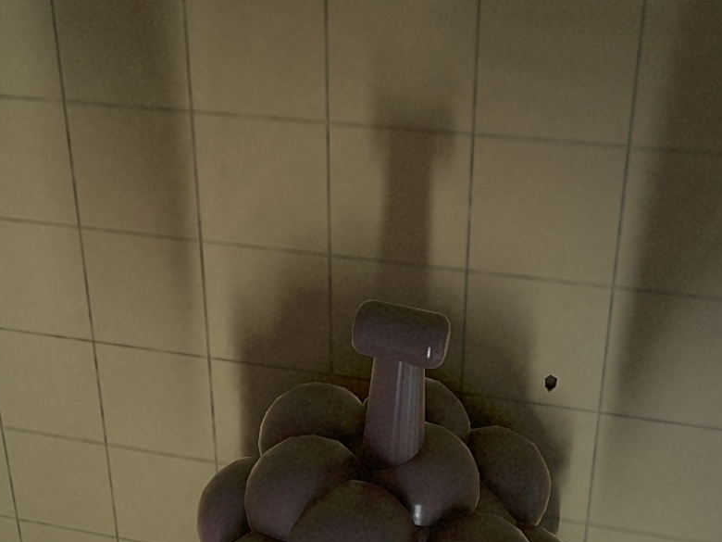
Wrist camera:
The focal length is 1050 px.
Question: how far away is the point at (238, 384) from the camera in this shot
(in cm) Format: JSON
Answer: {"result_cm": 21.1}

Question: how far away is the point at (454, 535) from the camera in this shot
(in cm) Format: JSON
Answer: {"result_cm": 16.2}

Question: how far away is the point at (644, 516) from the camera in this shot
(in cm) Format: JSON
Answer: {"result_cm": 19.9}

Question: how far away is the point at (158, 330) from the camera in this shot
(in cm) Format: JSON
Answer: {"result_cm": 21.0}

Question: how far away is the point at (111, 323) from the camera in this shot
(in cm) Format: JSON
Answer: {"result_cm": 21.3}

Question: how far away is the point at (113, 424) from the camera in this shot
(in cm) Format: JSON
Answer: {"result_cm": 22.4}

